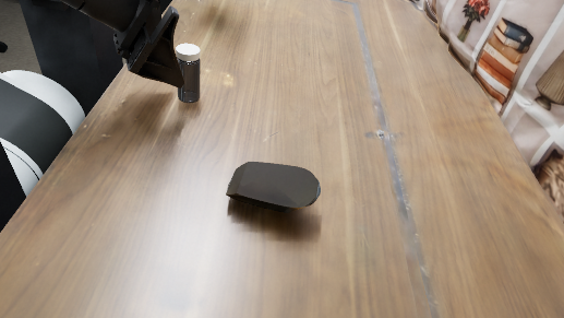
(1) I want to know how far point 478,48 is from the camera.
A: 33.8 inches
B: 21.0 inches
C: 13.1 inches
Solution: A
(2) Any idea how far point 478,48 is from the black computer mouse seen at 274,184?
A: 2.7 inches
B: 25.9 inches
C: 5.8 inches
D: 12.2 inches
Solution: B
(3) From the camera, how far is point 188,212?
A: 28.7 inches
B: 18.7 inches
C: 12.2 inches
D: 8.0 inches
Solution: B
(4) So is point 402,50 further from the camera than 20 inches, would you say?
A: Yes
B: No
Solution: A
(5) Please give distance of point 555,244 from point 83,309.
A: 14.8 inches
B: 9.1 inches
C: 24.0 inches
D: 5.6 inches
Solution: C
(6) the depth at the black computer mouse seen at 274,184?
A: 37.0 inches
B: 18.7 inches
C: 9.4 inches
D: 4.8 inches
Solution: B
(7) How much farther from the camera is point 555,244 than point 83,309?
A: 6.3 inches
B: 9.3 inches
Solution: A
